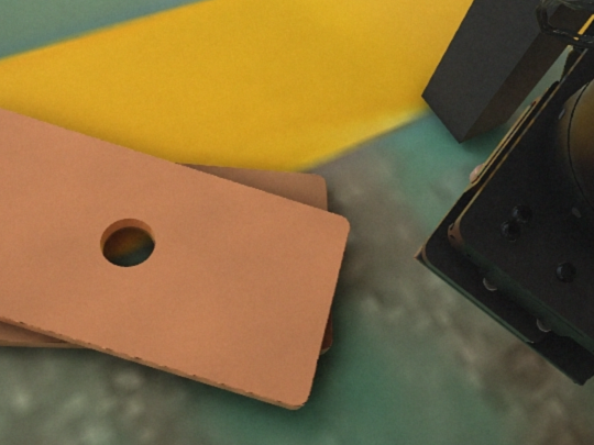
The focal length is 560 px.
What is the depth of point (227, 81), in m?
0.352
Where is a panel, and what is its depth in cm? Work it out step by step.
Location: (252, 333)
Endpoints: (104, 352), (163, 159)
Size in the image = √((163 - 104)² + (352 - 159)²) = 202 px
True size ≈ 10.1 cm
Depth = focal length · true size / size in the image = 560 · 10.1 / 202 = 28.0 cm
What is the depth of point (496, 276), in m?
0.167
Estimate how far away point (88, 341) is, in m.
0.245
